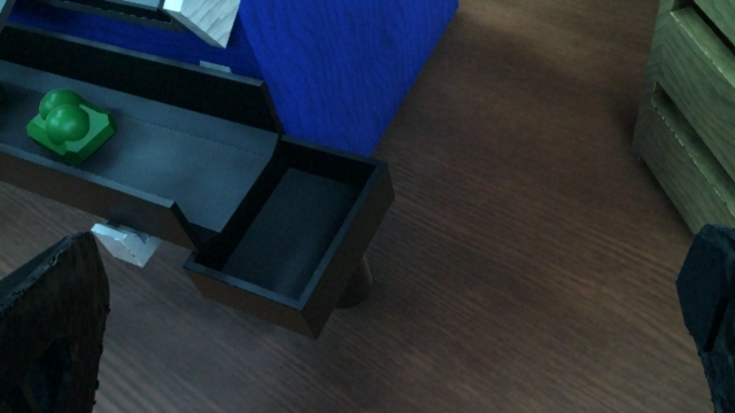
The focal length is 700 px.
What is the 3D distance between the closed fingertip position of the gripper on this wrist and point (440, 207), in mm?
228

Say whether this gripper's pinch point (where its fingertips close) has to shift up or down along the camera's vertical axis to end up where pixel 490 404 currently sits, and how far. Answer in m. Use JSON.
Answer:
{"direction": "down", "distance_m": 0.068}

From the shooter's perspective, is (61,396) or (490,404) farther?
(490,404)

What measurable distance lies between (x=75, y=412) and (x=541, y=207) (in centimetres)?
25.8

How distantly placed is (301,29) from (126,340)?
0.534 ft

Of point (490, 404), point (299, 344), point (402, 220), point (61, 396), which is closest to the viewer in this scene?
point (61, 396)

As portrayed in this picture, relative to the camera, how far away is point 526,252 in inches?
12.31

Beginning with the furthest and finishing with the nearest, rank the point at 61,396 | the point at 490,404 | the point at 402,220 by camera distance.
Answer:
the point at 402,220
the point at 490,404
the point at 61,396

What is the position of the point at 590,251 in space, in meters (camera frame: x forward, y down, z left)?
(0.308, 0.020, -0.098)

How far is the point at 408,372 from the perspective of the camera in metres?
0.289

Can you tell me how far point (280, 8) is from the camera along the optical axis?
252 millimetres

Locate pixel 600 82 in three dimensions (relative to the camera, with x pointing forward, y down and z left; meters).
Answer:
(0.366, -0.065, -0.121)

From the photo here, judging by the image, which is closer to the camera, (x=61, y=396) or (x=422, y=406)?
(x=61, y=396)

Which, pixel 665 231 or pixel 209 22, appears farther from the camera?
pixel 665 231

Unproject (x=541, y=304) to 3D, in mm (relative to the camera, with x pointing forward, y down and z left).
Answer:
(297, 41, -73)

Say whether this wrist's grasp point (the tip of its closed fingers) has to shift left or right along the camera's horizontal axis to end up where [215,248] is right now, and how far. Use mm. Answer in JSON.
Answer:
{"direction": "left", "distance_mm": 58}

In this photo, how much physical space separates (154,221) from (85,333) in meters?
0.123

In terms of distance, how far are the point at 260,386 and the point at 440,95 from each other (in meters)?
0.180

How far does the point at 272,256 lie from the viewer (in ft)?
0.837

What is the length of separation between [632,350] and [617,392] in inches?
0.76

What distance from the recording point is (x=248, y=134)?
0.844 feet

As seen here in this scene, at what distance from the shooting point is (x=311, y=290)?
0.734ft

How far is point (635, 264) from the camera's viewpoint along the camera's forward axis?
30.0 cm

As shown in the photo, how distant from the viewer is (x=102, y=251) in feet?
1.162

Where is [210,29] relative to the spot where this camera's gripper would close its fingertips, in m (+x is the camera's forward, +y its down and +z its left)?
(0.111, -0.065, 0.053)

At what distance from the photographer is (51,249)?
100 millimetres

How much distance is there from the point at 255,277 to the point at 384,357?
7.4cm
